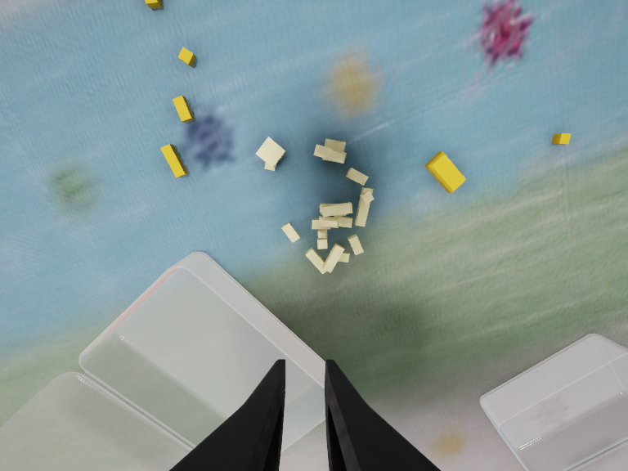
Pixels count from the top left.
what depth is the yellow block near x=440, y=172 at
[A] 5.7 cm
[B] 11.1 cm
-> B
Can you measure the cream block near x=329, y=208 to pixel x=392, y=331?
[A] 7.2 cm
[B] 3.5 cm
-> A
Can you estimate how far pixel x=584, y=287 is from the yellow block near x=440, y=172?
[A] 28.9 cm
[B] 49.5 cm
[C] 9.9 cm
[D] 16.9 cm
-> C
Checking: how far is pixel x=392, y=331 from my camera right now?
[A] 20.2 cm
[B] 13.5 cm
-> B
